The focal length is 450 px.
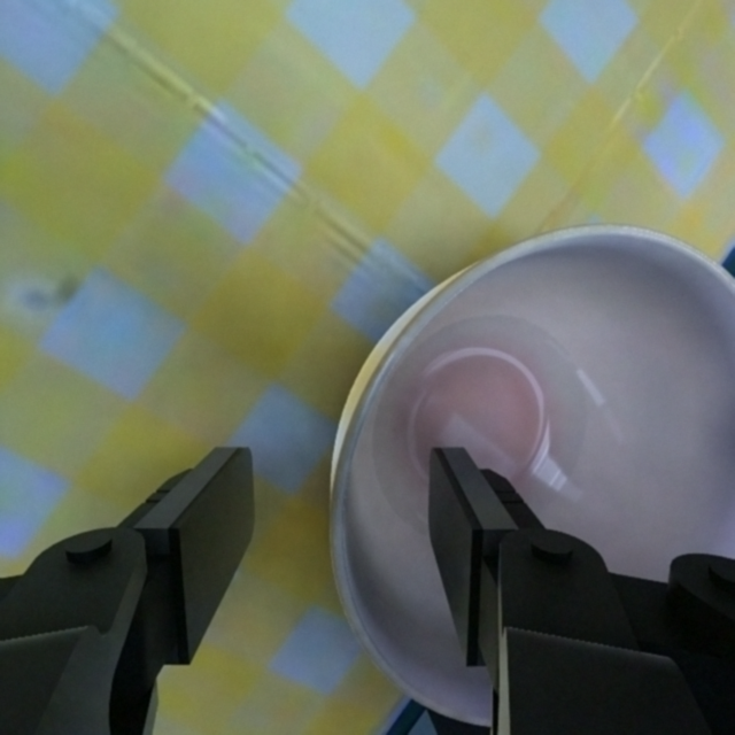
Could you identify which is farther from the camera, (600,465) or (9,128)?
(600,465)

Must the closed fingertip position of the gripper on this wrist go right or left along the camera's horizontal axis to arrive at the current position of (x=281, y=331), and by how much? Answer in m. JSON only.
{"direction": "left", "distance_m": 0.019}

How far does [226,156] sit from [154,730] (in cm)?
17.8

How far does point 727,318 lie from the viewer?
0.108 m

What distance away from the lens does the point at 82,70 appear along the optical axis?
0.359 ft

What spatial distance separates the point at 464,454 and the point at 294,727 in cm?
13.5

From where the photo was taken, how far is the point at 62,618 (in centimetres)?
4.4

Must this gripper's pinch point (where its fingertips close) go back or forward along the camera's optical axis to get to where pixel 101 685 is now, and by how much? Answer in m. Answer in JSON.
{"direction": "back", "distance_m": 0.056}

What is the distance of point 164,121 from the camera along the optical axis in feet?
0.380

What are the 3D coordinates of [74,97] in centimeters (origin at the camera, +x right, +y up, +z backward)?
(-7.2, 6.6, -11.0)

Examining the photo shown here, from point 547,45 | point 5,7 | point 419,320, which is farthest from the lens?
point 547,45

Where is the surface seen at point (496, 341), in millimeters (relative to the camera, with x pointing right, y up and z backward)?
(42, 8, -144)

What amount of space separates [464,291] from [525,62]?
0.262 ft

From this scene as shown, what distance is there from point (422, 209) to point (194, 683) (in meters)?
0.167

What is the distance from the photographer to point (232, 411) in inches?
5.23

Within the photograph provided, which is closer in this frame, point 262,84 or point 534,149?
point 262,84

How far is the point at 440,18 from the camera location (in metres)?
0.130

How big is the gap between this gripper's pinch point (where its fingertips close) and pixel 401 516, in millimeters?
51

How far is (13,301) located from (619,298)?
160mm

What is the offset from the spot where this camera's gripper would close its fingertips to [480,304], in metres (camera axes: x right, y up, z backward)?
(0.039, 0.046, -0.035)

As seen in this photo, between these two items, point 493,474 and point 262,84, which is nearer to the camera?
point 493,474

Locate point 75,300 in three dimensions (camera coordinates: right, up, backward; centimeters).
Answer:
(-7.7, 1.8, -11.7)

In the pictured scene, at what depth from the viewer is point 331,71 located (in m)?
0.124

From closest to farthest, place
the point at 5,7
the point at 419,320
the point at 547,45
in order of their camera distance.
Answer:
the point at 419,320 < the point at 5,7 < the point at 547,45

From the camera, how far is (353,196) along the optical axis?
0.132 meters

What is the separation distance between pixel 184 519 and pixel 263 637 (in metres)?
0.107

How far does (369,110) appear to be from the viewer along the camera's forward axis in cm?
12.9
